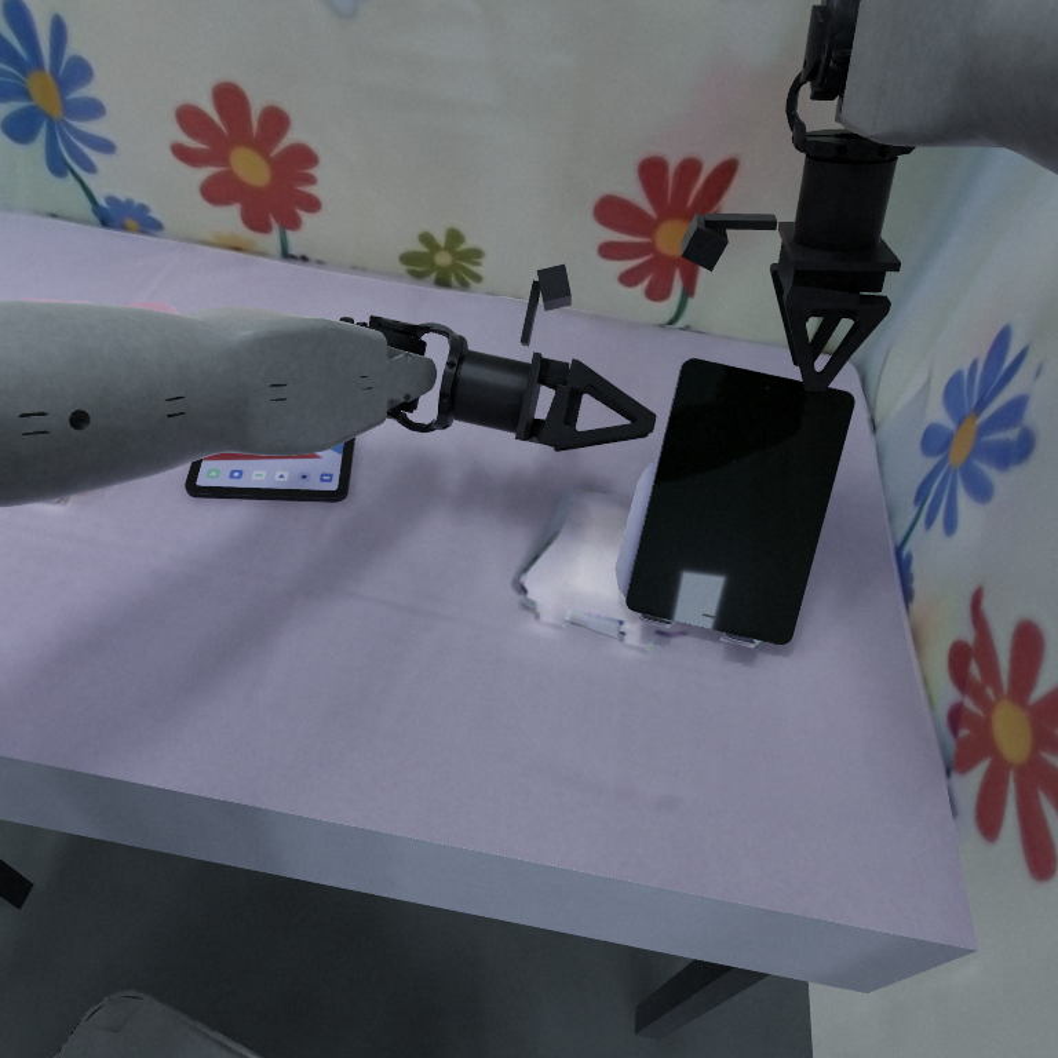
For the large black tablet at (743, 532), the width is 5 in.
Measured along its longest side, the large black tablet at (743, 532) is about 8 in.
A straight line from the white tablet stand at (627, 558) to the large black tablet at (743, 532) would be 4 in long.
